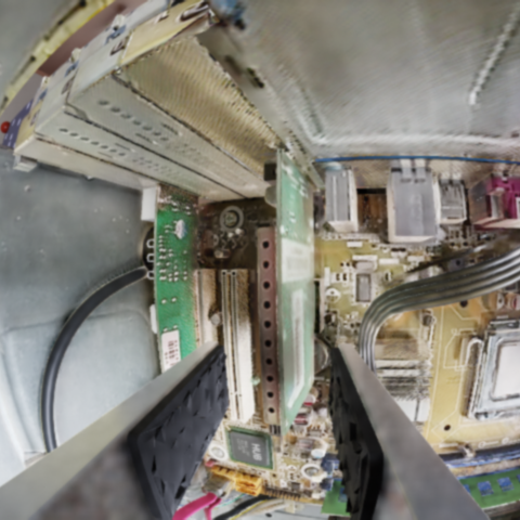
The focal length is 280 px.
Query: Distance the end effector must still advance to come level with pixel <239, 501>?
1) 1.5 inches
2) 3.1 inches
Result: 2
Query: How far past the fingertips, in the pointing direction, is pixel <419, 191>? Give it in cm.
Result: 1.5 centimetres
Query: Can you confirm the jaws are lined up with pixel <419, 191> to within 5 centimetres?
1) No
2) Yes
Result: 1
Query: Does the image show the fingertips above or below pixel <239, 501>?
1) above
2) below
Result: 1
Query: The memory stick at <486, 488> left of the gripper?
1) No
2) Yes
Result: 1
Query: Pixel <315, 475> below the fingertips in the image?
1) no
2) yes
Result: 2
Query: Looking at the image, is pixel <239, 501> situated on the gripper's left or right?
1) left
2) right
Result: 1
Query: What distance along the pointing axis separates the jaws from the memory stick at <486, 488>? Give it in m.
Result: 0.012 metres
